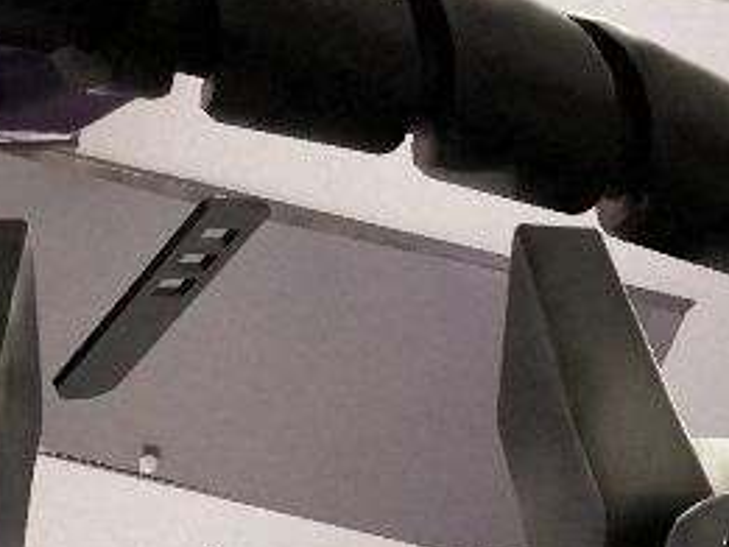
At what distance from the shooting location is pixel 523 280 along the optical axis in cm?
12.9

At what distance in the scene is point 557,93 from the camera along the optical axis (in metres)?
0.078

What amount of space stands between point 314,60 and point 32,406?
6.9cm

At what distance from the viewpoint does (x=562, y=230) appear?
0.429ft

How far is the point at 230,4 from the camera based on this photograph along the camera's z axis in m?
0.067

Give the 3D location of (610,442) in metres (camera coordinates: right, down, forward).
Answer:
(0.016, 0.011, 0.107)

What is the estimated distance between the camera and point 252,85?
7.0 centimetres

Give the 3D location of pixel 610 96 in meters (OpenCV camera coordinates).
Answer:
(0.012, -0.009, 0.080)

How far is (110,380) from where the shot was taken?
137 mm

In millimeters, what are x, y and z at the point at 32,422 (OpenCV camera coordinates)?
(-27, 12, 132)

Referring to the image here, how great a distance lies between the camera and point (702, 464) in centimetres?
10.6

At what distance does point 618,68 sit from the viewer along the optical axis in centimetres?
8.3

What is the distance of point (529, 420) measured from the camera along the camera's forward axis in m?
0.128
